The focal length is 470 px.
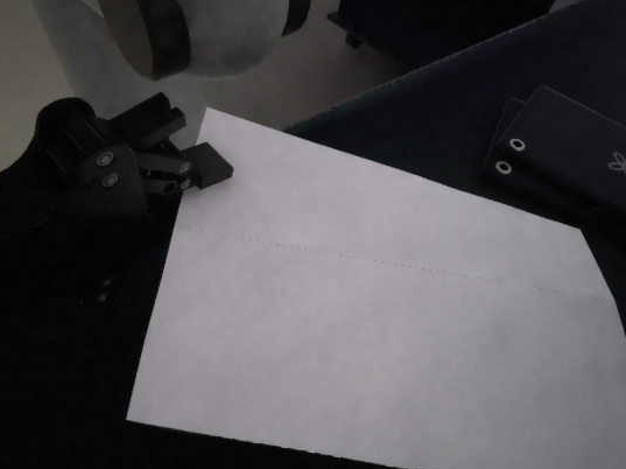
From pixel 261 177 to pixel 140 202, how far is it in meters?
0.07

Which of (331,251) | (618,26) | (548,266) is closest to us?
(331,251)

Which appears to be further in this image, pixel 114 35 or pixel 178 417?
pixel 114 35

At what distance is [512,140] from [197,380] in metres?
0.37

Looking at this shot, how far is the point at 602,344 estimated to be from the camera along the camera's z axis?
0.24m

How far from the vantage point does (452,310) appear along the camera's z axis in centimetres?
21.4

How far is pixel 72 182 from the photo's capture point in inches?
5.63

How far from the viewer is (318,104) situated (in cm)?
156.8

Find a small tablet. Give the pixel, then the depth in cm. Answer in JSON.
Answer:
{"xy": [591, 216], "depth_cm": 39.9}

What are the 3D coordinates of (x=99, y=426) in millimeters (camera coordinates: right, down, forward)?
(-122, 110, 262)

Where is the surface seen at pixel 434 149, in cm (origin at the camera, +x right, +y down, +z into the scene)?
(11.1, -7.7, 43.2)

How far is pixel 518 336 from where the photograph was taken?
8.69 inches

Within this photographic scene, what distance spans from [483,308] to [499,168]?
228mm

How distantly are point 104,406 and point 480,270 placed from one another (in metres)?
0.23

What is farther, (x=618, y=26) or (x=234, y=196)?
(x=618, y=26)

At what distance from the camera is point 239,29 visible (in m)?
0.36

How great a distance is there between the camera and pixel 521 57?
53.8cm

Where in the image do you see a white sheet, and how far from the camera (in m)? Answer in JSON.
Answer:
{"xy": [508, 340], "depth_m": 0.218}

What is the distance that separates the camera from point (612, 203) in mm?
396
